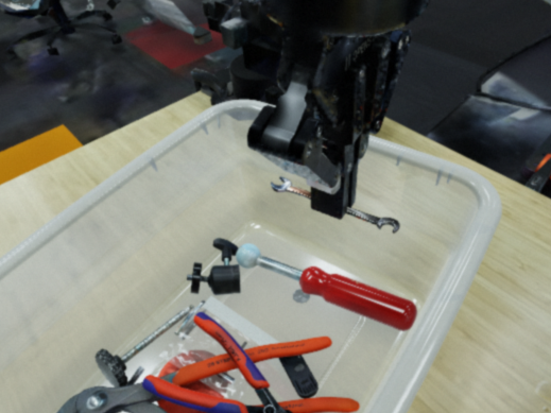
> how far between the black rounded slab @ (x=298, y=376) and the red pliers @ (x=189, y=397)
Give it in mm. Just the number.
92
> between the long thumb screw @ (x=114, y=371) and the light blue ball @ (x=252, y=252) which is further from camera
light blue ball
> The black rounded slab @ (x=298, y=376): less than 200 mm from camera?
no
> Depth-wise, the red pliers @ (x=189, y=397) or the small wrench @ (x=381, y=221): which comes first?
small wrench
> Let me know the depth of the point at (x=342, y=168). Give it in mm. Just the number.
258
